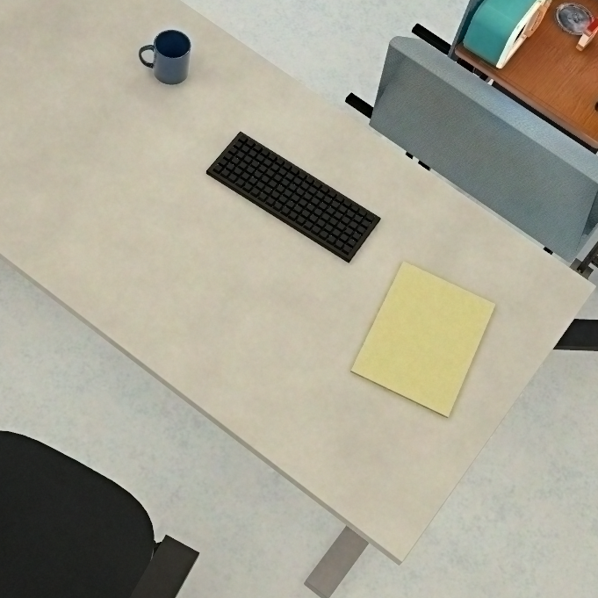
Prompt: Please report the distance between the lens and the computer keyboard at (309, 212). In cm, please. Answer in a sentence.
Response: Measured from the camera, the computer keyboard at (309, 212) is 235 cm away.

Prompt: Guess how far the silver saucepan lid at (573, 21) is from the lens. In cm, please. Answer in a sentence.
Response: The range from the camera to the silver saucepan lid at (573, 21) is 275 cm.

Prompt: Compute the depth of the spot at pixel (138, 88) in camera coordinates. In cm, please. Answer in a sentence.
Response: The depth of the spot at pixel (138, 88) is 244 cm.

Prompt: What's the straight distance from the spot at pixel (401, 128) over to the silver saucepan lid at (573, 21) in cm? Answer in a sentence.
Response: The spot at pixel (401, 128) and the silver saucepan lid at (573, 21) are 49 cm apart.

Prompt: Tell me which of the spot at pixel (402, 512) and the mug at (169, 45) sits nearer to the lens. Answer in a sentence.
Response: In the depth comparison of the spot at pixel (402, 512) and the mug at (169, 45), the closer one is the spot at pixel (402, 512).

